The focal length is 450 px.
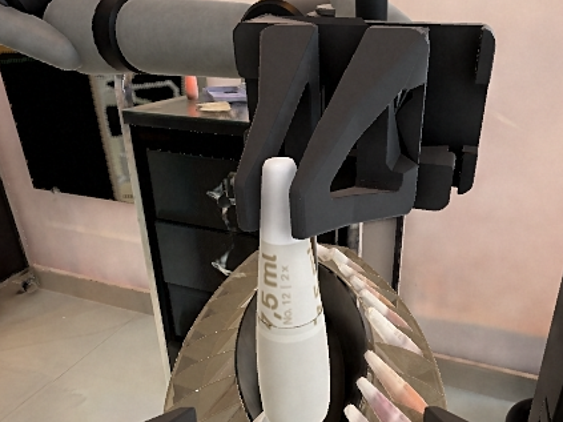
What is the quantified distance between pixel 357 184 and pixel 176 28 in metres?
0.244

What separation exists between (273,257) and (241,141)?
2.126 feet

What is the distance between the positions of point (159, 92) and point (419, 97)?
4.392 ft

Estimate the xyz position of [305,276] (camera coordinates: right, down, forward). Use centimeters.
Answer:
(0.7, 1.8, 12.4)

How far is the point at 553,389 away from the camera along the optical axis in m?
0.730

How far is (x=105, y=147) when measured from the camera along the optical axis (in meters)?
1.564

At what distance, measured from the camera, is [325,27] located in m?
0.159

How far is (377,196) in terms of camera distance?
0.483 ft

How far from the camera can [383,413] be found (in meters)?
0.359

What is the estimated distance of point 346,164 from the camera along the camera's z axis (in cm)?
18.1

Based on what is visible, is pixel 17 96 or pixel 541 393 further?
pixel 17 96

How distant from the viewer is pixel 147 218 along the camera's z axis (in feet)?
2.975

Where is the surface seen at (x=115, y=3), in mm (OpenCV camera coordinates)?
(-129, -164, 379)

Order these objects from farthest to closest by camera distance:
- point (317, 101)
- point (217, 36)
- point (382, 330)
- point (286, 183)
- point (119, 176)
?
point (119, 176) > point (382, 330) > point (217, 36) > point (317, 101) > point (286, 183)

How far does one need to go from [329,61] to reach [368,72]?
0.035 meters

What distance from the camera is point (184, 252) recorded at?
89.4cm

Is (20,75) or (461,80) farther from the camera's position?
(20,75)
